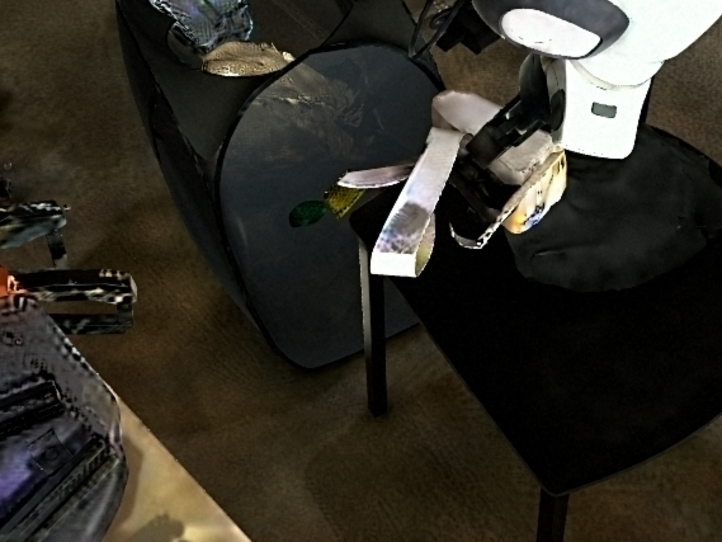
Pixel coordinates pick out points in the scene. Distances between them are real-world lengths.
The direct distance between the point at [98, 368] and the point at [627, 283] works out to 1.0 m.
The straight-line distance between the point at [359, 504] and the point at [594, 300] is 0.6 m.
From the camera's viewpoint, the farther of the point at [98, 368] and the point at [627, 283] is the point at [98, 368].
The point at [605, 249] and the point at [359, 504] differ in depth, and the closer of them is the point at [605, 249].
